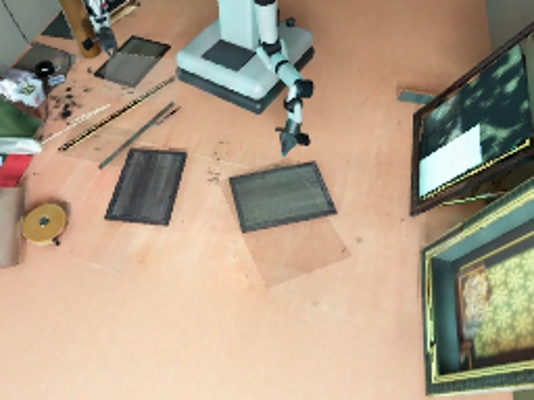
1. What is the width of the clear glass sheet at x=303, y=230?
0.3 metres
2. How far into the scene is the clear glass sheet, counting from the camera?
1.4 metres
